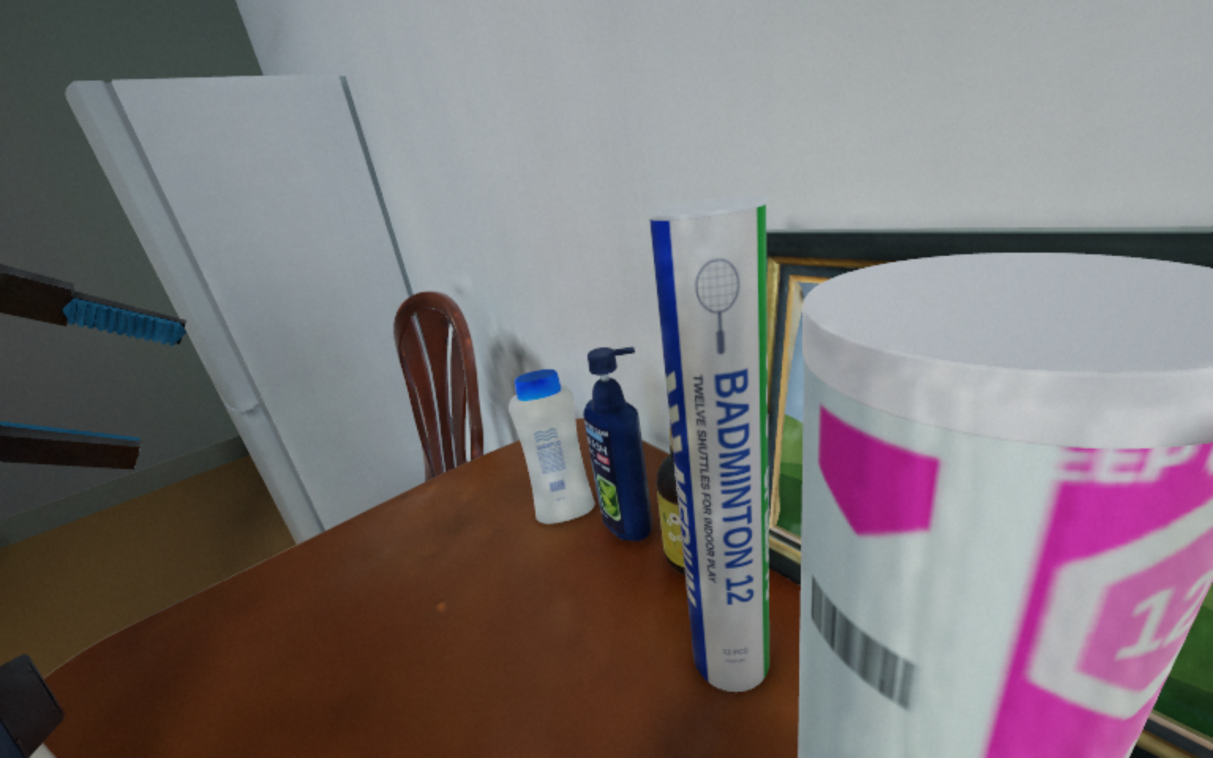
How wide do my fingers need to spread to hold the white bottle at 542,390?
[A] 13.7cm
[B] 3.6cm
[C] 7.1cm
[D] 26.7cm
[C] 7.1cm

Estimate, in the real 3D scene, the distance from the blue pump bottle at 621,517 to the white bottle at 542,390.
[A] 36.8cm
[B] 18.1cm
[B] 18.1cm

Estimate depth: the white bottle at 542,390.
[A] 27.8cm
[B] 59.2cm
[B] 59.2cm

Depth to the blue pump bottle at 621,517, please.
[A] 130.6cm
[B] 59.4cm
[B] 59.4cm

